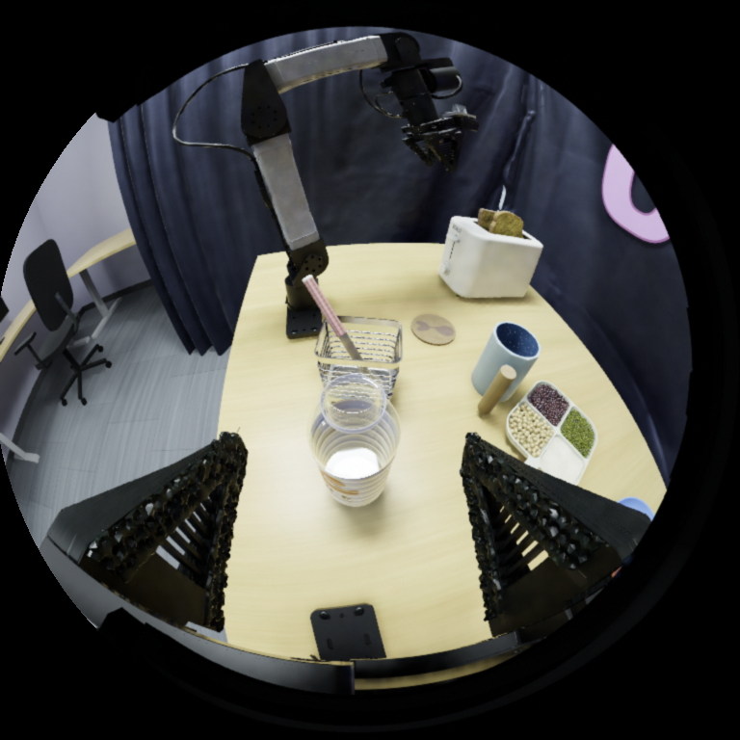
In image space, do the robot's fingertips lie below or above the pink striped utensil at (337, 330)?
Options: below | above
below
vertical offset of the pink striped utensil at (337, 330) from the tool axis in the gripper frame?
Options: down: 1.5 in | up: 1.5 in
down: 1.5 in
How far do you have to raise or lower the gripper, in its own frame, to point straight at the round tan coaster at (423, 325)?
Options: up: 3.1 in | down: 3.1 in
down: 3.1 in
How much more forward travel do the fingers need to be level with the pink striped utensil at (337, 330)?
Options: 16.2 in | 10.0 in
10.0 in
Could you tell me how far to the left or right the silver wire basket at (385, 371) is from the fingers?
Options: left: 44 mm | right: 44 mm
right: 44 mm
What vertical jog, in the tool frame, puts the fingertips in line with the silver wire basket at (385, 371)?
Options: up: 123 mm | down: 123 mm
down: 123 mm
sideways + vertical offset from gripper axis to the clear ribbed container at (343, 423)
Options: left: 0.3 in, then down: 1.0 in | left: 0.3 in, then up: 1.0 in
left: 0.3 in, then down: 1.0 in
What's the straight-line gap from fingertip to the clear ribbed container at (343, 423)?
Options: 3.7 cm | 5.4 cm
5.4 cm
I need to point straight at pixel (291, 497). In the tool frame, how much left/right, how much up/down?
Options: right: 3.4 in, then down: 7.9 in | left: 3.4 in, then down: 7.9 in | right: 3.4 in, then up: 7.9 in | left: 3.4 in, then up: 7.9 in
left: 3.4 in, then down: 7.9 in
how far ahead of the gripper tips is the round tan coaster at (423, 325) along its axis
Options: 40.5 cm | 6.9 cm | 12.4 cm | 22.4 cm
40.5 cm
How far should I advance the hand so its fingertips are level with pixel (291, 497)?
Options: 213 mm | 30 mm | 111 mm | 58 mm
111 mm
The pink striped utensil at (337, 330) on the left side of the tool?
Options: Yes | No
Yes
